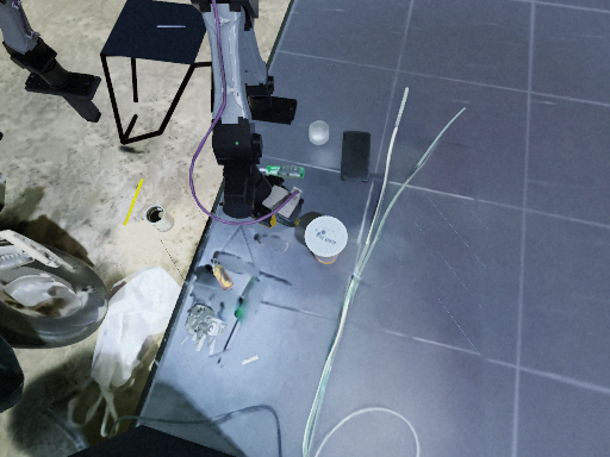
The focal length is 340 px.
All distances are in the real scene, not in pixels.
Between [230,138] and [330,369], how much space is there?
0.525 metres

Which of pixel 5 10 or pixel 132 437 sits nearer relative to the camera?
pixel 132 437

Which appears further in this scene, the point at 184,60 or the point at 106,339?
the point at 184,60

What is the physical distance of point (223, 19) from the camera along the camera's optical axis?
1.726ft

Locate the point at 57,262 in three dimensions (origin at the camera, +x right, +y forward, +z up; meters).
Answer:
(-0.562, 0.770, -0.077)

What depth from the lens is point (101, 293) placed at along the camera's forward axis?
914mm

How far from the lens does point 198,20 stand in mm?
1029

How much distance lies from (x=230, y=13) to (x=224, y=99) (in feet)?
0.418

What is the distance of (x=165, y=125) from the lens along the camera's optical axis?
0.979m

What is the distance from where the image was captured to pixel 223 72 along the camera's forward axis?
1.795ft

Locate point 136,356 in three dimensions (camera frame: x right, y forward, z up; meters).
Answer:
(-0.438, 0.880, -0.333)

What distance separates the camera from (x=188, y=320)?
2.505 feet

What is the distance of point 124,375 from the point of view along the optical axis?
865mm

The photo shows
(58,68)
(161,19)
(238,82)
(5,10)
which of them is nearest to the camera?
(238,82)

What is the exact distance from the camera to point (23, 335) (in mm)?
685

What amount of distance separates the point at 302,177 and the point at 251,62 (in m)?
0.298

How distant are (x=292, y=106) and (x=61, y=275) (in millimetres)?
778
